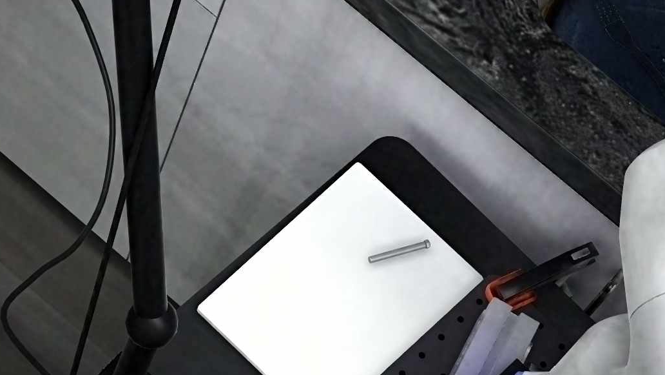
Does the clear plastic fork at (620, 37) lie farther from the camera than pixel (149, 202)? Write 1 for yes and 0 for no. 1
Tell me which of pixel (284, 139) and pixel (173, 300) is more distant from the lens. Looks like pixel (173, 300).
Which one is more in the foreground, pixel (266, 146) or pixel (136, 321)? Closer: pixel (136, 321)
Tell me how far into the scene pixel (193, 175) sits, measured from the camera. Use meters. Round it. 2.2 meters, roughly.
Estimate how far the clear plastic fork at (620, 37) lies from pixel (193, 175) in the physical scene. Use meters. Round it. Approximately 0.5 meters.
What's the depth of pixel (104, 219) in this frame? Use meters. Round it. Its depth is about 2.4 meters.
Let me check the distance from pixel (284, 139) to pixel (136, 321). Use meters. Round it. Around 0.5 meters, point to point.
